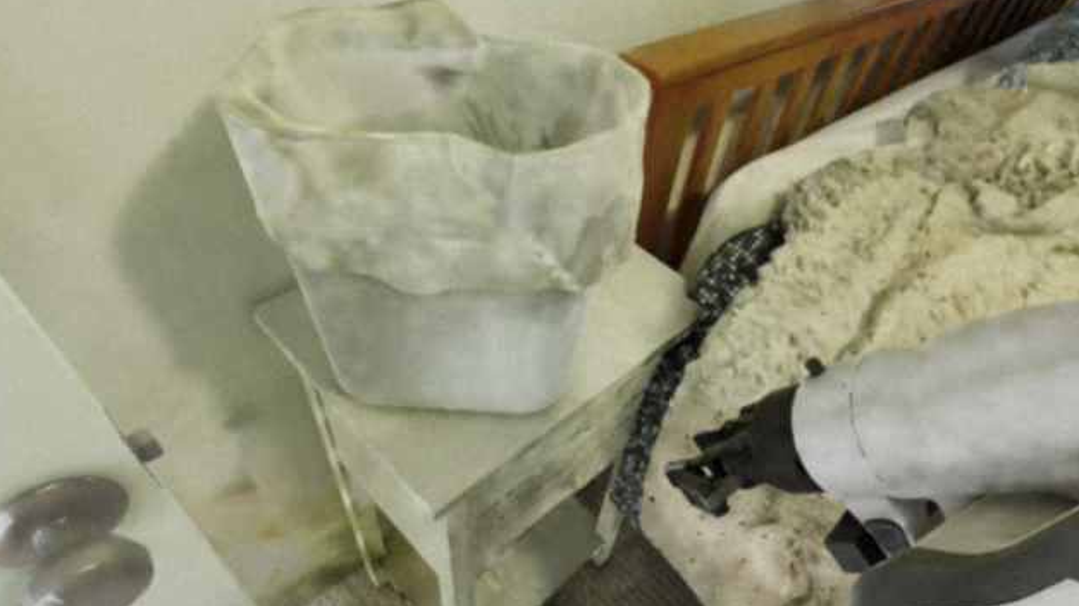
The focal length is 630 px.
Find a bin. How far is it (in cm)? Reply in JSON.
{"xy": [386, 185], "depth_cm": 37.5}
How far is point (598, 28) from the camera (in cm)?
74.3
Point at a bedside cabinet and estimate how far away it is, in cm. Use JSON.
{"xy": [458, 479], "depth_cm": 53.0}
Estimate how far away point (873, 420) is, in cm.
33.4
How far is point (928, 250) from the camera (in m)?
0.652
